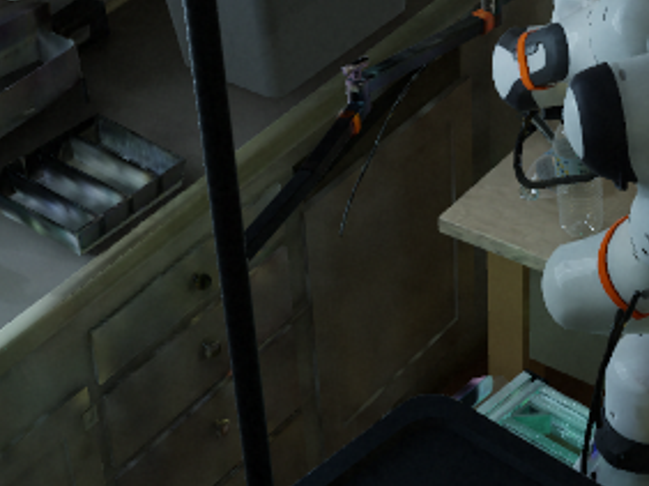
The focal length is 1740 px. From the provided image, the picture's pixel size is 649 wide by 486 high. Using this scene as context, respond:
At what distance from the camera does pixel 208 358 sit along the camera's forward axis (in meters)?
2.79

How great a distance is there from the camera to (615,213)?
97.89 inches

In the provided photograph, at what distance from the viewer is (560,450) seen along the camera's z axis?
7.349ft

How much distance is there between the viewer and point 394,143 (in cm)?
303.0

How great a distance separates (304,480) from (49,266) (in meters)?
0.73

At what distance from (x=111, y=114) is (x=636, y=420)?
112.3 centimetres

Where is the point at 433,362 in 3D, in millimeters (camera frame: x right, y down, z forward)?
(213, 234, 3433)

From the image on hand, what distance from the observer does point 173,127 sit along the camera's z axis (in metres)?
2.75

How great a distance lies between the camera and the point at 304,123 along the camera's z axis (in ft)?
8.99

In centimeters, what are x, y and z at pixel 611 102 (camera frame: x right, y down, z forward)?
(26.5, -13.0, 163.6)

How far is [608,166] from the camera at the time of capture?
1663 mm

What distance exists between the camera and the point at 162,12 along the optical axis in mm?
3049

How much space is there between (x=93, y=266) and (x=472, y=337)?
1.28 meters

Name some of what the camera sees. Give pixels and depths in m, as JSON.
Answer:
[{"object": "kitchen drawer", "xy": [118, 325], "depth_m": 2.564}]
